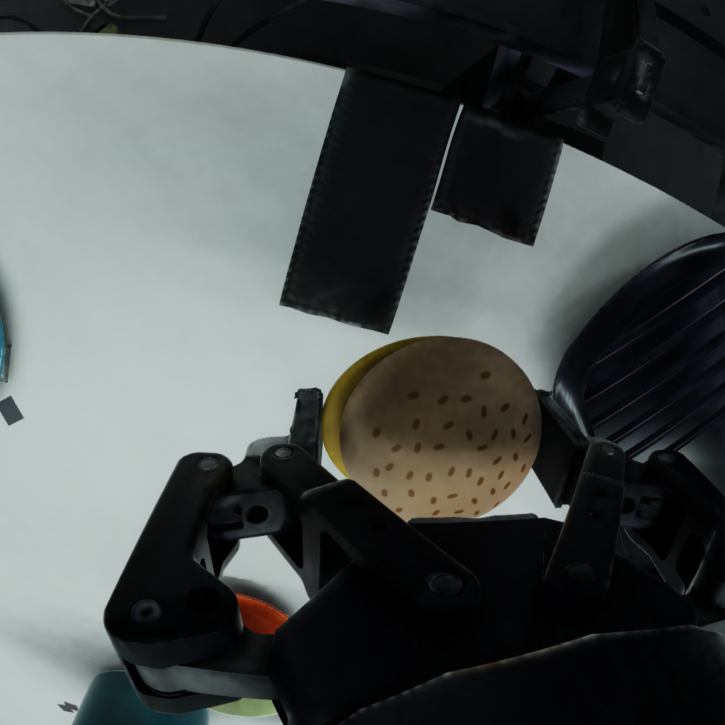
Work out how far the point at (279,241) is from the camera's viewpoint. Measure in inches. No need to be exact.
About 8 in.
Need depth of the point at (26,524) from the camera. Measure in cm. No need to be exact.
About 25 cm.
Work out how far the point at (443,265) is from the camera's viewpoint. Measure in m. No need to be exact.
About 0.21 m.
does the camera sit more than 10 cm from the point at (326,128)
Yep.
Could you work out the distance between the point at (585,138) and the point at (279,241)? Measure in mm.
About 869 mm.
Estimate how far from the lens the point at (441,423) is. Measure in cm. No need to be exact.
About 13 cm.
